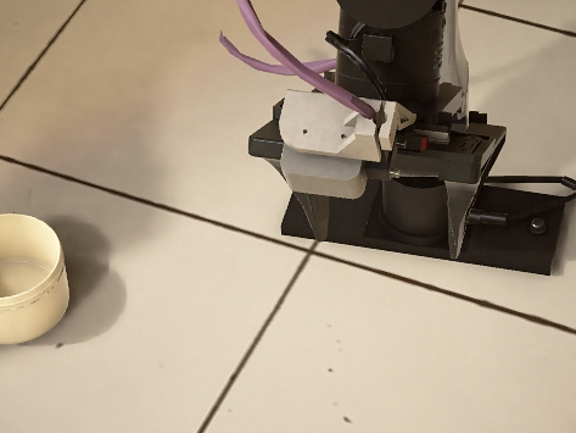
Tell me the distance from the viewpoint to pixel (247, 392).
=> approx. 1.55 metres
Find the distance between pixel (531, 218) and the camera.
=> approx. 1.64 metres
What's the spatial distance between pixel (247, 392) and pixel (43, 354)?
=> approx. 0.16 metres
Depth to pixel (121, 45), please.
=> approx. 1.81 metres
Could you tell me how far apart pixel (531, 218) and pixel (189, 23) really are?
=> approx. 0.37 metres
Let me know the depth of pixel (189, 23).
=> approx. 1.83 metres
Along the viewing direction, how far away is pixel (95, 244)?
=> approx. 1.66 metres
Does pixel (200, 284) fall at a range of less than 0.8 metres from the camera? Reply YES or NO.
=> NO
